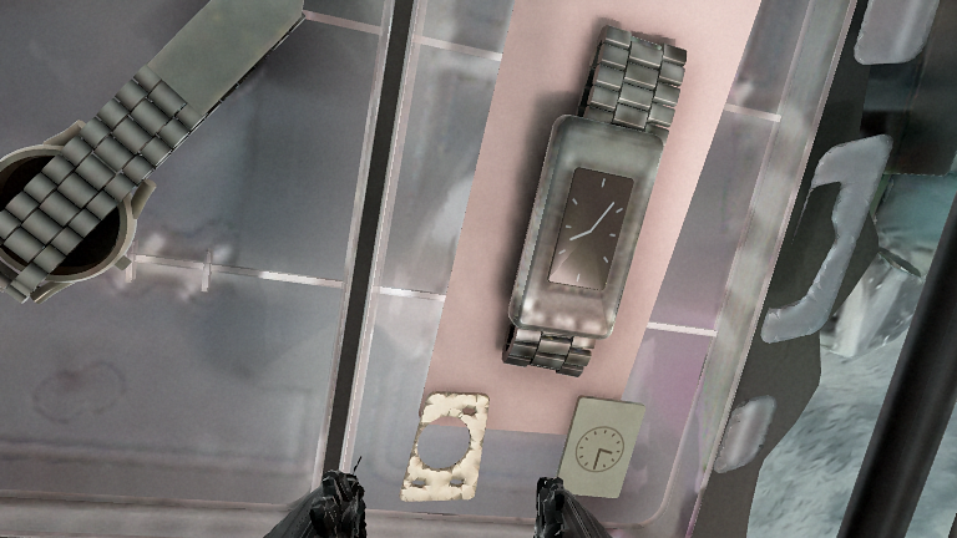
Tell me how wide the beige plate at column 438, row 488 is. about 0.7 inches
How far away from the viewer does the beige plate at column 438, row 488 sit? about 6.6 inches
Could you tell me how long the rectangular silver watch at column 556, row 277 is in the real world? about 3.0 inches
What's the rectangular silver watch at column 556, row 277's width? about 1.0 inches
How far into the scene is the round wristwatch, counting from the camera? about 5.0 inches
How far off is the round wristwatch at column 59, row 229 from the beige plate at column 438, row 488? about 4.1 inches
